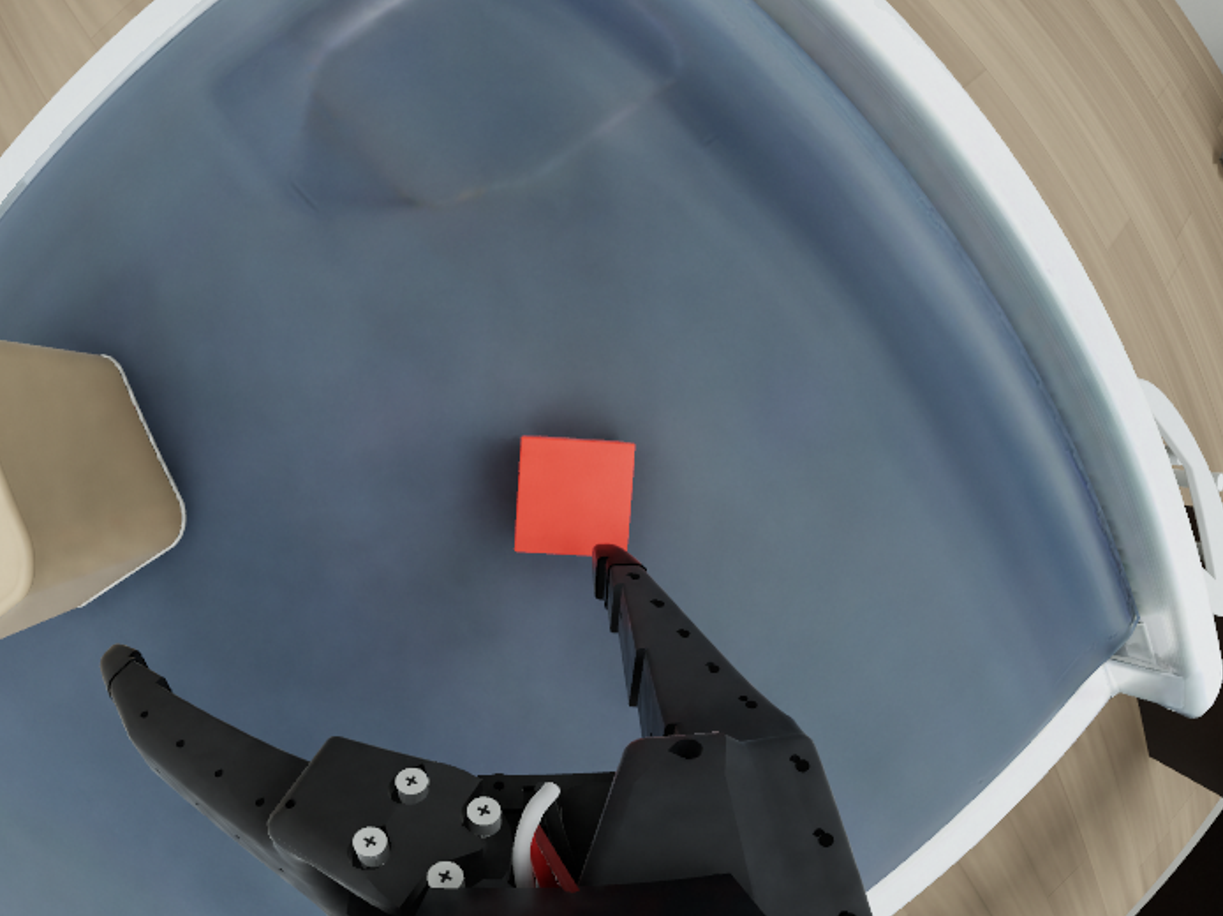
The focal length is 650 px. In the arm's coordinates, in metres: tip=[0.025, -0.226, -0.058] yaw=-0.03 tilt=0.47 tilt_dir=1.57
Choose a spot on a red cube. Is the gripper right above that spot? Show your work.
Red cube: pixel (561, 509)
Going straight down, the gripper lands at: (534, 544)
Error right in the image ≈ 0.007 m
Error up in the image ≈ 0.009 m
Image right, in the arm's axes = (cos(yaw), sin(yaw)) = (cos(-0.03), sin(-0.03)) = (1.000, -0.030)
Image up, in the arm's axes = (-sin(yaw), cos(yaw)) = (0.030, 1.000)
Move = error right * image right + error up * image up = 0.007 * (1.000, -0.030) + 0.009 * (0.030, 1.000) = (0.007, 0.009) m
Goal = tip + move = (0.025, -0.226) + (0.007, 0.009) = (0.032, -0.217) m
Length of the move = sqrt(0.007^2 + 0.009^2) = 0.011 m
Lined up (within 0.02 m)? 0.011 < 0.02, so yes
